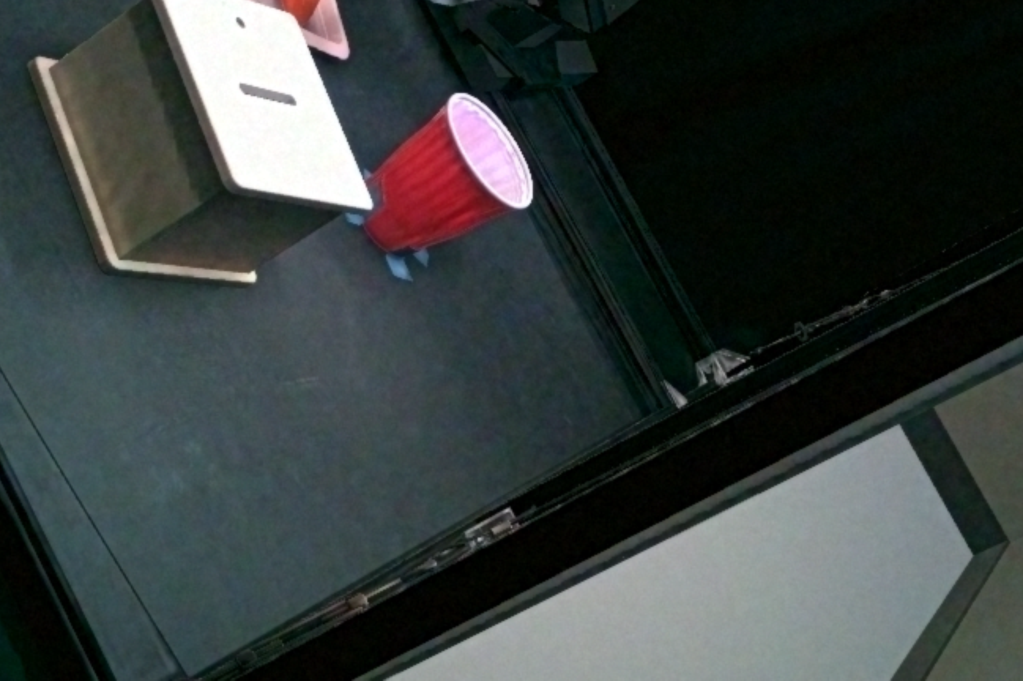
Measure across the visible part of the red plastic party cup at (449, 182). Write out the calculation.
Real size ≈ 13.5 cm
Opposite edges: (376, 242), (510, 134)
Apparent size = √((510 - 376)² + (242 - 134)²) = 172 px
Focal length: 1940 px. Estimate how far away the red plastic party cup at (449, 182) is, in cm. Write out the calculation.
Depth = focal length × real size / apparent size = 1940 × 13.5 / 172 = 152.3 cm
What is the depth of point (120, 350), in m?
1.14
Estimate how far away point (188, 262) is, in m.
1.22
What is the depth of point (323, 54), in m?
1.56
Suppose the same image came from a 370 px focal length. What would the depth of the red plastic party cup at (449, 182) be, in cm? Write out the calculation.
Depth = focal length × real size / apparent size = 370 × 13.5 / 172 = 29.0 cm
